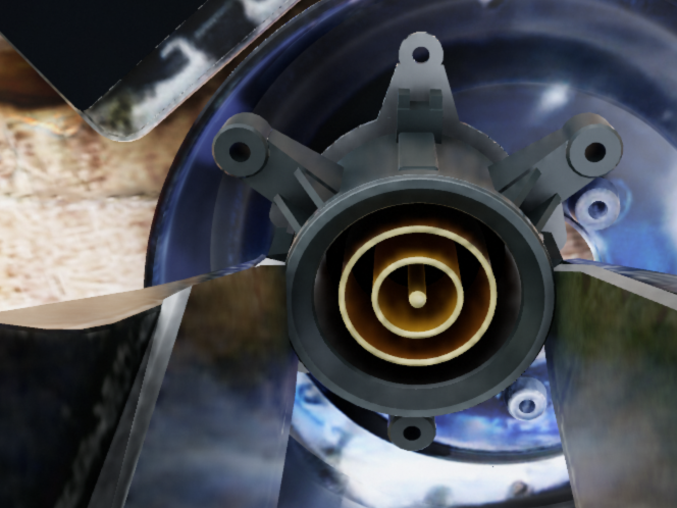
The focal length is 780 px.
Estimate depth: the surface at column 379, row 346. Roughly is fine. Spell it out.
eleven centimetres
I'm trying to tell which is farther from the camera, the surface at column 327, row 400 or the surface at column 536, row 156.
the surface at column 327, row 400
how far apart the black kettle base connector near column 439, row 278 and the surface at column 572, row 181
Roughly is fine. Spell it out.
three centimetres
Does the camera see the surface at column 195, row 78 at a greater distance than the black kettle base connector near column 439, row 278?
yes
